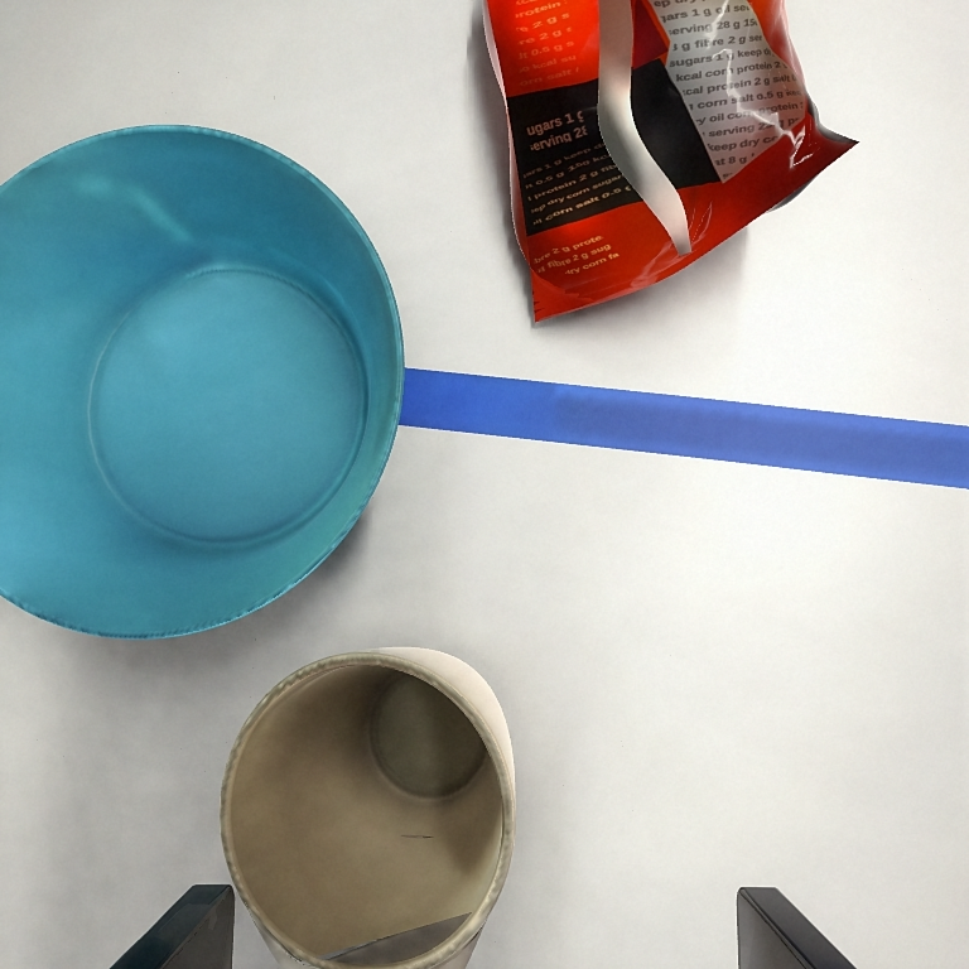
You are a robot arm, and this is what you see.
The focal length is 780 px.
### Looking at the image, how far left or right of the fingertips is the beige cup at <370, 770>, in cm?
4 centimeters to the left

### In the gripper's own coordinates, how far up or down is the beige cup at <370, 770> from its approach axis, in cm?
1 centimeter down

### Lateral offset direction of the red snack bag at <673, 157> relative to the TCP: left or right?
right

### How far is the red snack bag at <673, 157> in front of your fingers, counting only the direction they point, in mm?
89 millimeters

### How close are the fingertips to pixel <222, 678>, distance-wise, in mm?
199 millimeters

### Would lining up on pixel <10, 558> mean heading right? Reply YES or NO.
NO

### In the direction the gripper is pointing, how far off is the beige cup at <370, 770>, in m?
0.16 meters

